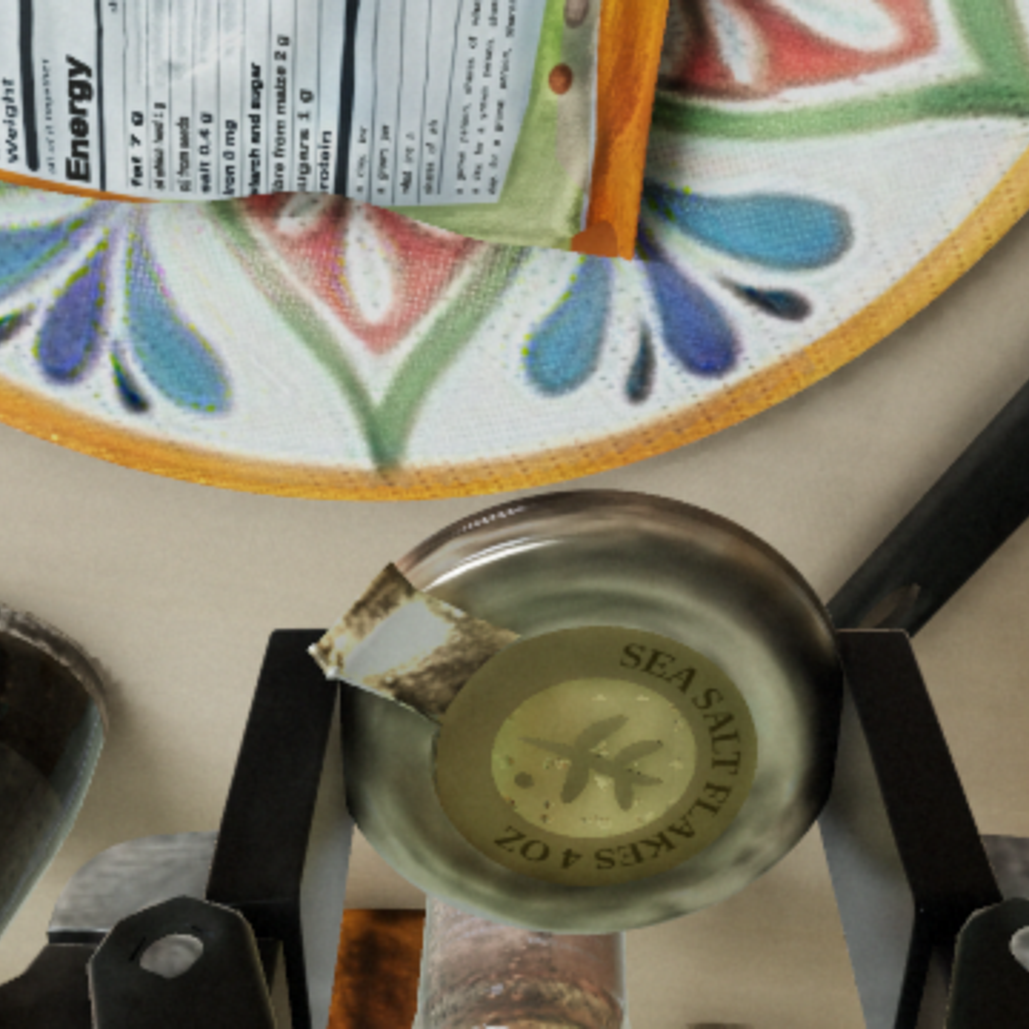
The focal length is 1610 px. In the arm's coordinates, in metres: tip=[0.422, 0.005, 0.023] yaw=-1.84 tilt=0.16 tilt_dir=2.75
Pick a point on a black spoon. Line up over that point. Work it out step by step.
Black spoon: pixel (953, 533)
Going straight down, the gripper lands at: (579, 143)
Gap right in the image ≈ 0.078 m
Gap up in the image ≈ -0.096 m
Image right, in the arm's axes = (cos(yaw), sin(yaw)) = (cos(-1.84), sin(-1.84)) = (-0.266, -0.964)
Image up, in the arm's axes = (-sin(yaw), cos(yaw)) = (0.964, -0.266)
Move = gap right × image right + gap up × image up = 0.078 × (-0.266, -0.964) + (-0.096) × (0.964, -0.266) = (-0.113, -0.050) m
New position = tip + move = (0.422, 0.005) + (-0.113, -0.050) = (0.309, -0.045) m
Distance to move = √((-0.113)² + (-0.050)²) = 0.124 m
Already lined up (within 0.02 m)? 0.124 ≥ 0.02, so no
